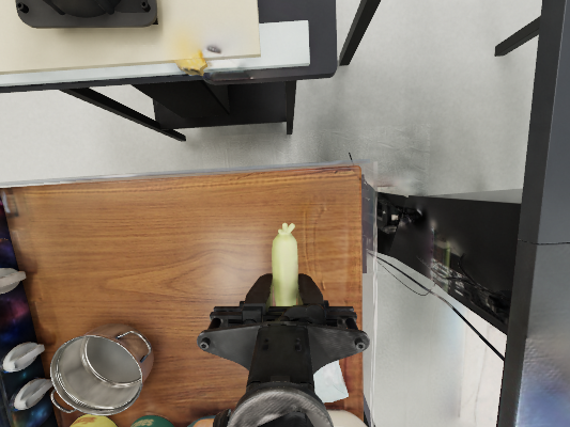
Measured in 3D, the distance from the point at (21, 133) to the silver pot at pixel (108, 362) is 48.9 inches.
Out of the point at (216, 28) and the silver pot at pixel (108, 362), closest to the camera is the point at (216, 28).
The camera is separated from the point at (18, 339) by 9.1 inches.
Between the point at (151, 50) and the point at (21, 133), the more distant from the lens is the point at (21, 133).
Of the point at (133, 344) and the point at (334, 105), the lower depth value goes to the point at (133, 344).
